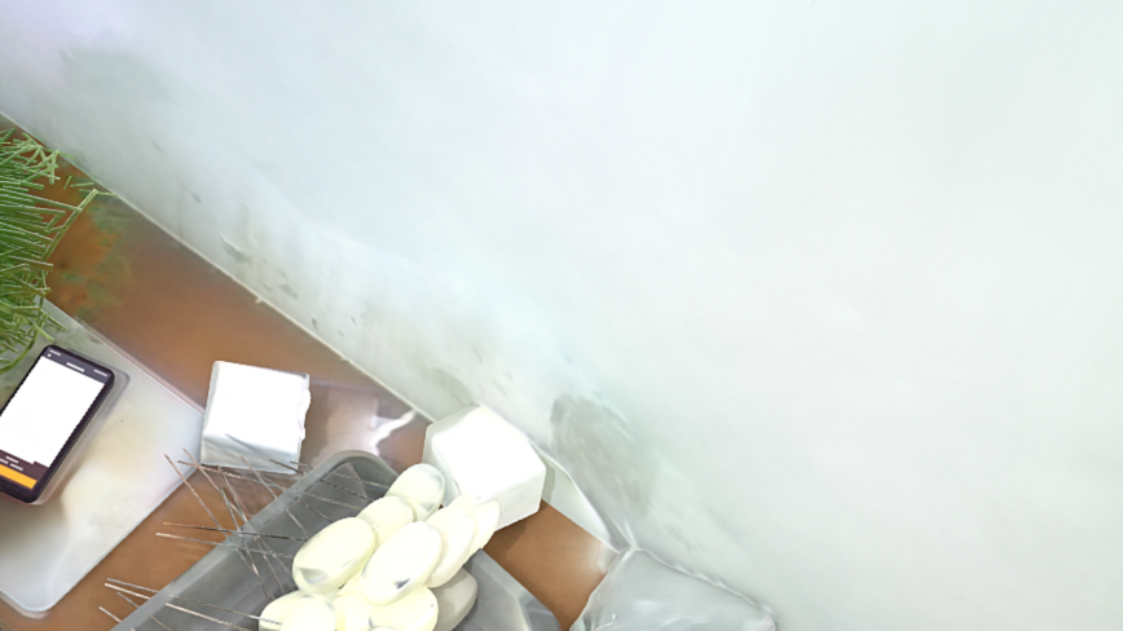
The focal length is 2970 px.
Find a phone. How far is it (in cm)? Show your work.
Location: (48, 407)
Opposite edges: (7, 398), (75, 443)
Apparent size = sqrt((75 - 7)^2 + (443 - 398)^2) = 82 px
True size ≈ 7.9 cm
Distance from the camera = focal length * true size / apparent size = 2970 * 7.9 / 82 = 286.1 cm
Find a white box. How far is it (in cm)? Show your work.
Location: (255, 422)
Opposite edges: (205, 411), (304, 425)
Apparent size = sqrt((304 - 205)^2 + (425 - 411)^2) = 100 px
True size ≈ 9.3 cm
Distance from the camera = focal length * true size / apparent size = 2970 * 9.3 / 100 = 276.2 cm
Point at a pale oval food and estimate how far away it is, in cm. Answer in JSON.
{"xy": [405, 555], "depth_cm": 269.9}
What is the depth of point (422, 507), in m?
2.770
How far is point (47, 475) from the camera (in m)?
2.787
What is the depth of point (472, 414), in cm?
282.3
